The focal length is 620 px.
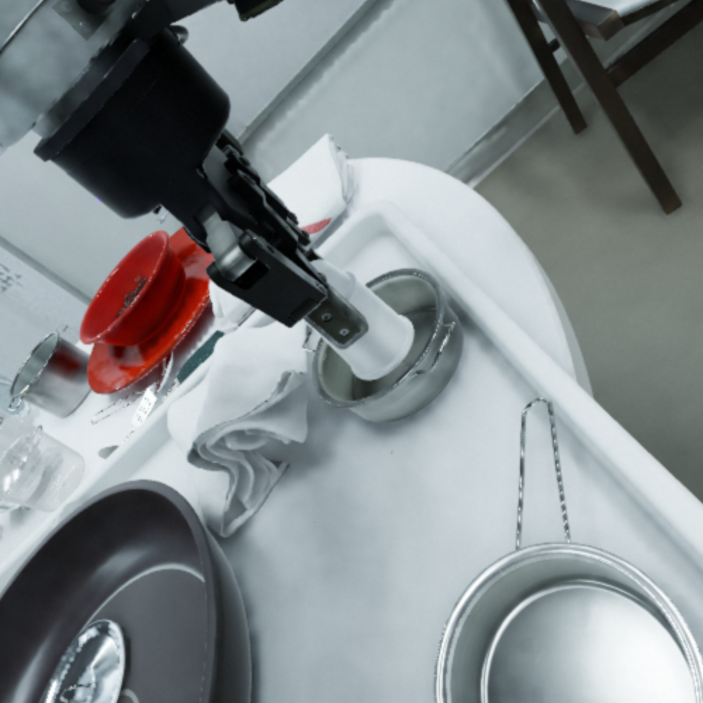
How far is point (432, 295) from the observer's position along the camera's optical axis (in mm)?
392

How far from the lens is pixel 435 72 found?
5.155 ft

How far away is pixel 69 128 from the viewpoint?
233 millimetres

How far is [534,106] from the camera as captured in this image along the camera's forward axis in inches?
66.26

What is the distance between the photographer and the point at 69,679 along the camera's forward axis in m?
0.434

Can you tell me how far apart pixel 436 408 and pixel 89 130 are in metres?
0.227

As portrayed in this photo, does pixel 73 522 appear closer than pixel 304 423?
No

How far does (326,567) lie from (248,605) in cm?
6.3

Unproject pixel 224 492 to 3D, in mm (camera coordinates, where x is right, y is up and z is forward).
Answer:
(-85, -94, 407)

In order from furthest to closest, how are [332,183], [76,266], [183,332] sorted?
[76,266]
[183,332]
[332,183]

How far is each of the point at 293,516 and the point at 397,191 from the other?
0.962ft

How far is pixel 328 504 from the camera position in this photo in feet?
1.223

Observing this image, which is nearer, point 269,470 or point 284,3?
point 269,470

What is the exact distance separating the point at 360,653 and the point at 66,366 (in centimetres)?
58.0

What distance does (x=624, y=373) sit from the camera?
3.739 feet

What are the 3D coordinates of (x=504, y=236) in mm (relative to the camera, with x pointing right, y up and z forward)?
(101, 75, 409)

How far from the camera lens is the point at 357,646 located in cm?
30.5
